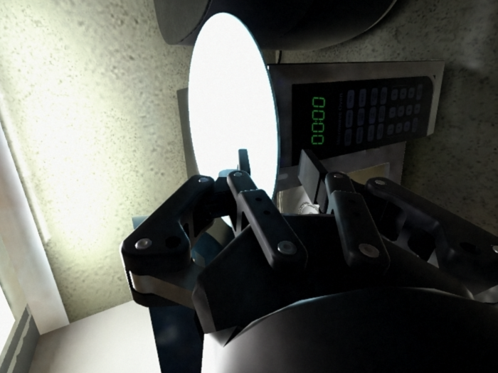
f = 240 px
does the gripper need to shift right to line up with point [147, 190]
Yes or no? No
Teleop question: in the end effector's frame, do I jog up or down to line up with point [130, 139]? Down
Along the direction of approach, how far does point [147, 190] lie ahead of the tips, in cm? 31.7 centimetres
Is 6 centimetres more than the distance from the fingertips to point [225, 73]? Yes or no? No
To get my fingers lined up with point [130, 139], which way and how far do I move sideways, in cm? Left by 24.5 centimetres
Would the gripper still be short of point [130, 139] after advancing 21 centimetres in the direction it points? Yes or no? Yes
